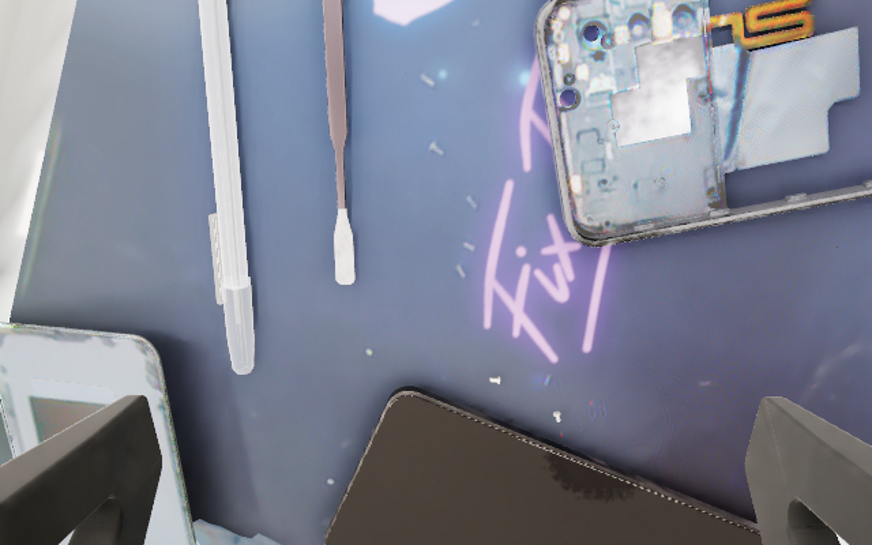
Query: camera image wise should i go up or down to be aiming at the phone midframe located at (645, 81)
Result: up
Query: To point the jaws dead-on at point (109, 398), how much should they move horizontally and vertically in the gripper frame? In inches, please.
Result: 4.3 inches left, then 3.4 inches down
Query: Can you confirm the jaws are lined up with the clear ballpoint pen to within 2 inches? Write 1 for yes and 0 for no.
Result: 0
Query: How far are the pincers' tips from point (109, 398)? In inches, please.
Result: about 6.9 inches
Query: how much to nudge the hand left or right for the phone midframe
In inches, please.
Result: 2.2 inches right
